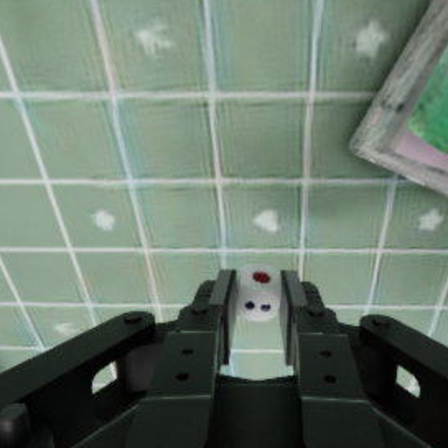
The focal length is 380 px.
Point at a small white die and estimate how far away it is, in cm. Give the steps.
Pixel: (254, 282)
Edges: (258, 263), (258, 320)
Span in pixels = 320 - 263 = 57 px
Actual span ≈ 2.3 cm
Distance from the camera = focal length · actual span / span in pixels = 380 · 2.3 / 57 = 15.3 cm
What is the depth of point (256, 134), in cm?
19.7
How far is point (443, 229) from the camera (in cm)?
22.9
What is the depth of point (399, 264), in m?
0.244
